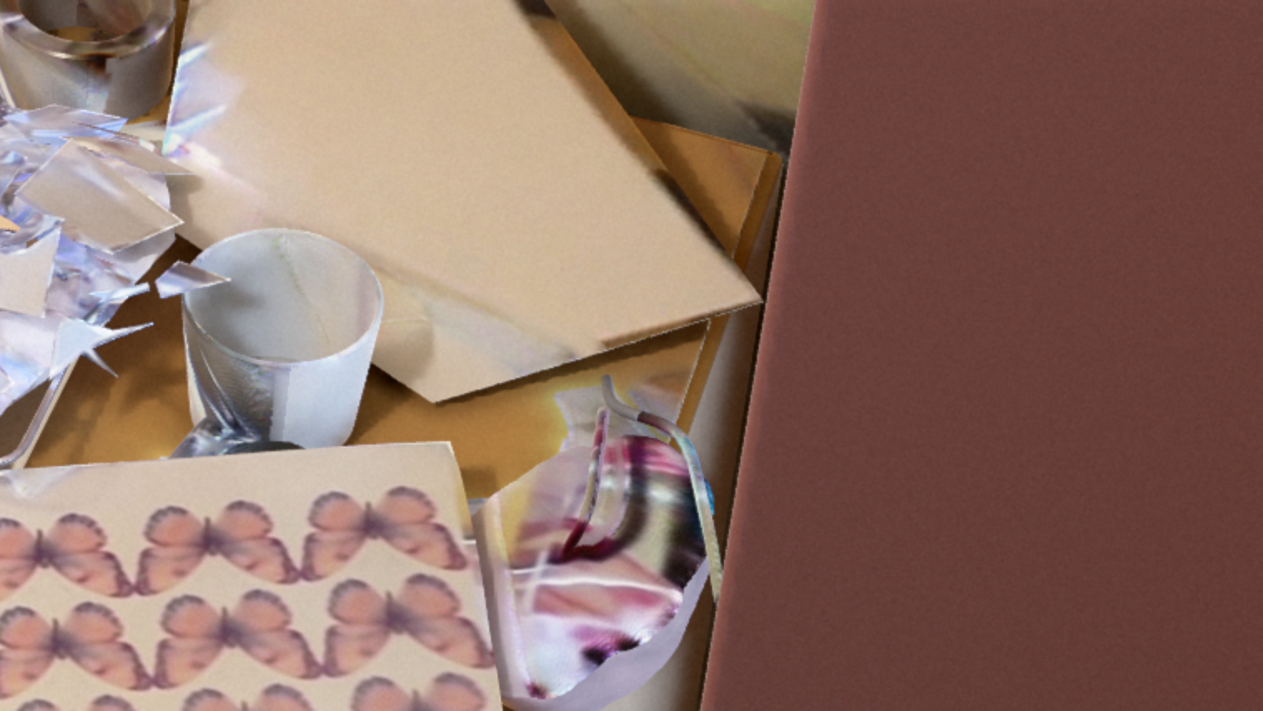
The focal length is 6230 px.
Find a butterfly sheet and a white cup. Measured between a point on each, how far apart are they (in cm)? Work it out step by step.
Butterfly sheet: at (122, 660), depth ≈ 212.9 cm
White cup: at (280, 340), depth ≈ 228.3 cm
Offset in the image plane ≈ 12.7 cm
Depth offset = 228.3 − 212.9 = 15.4 cm
Straight-line distance = √(offset in the image plane² + depth offset²) = √(12.7² + 15.4²) = 20.0 cm
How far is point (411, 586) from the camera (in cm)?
215.8
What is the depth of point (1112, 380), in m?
1.068
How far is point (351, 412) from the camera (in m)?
2.247
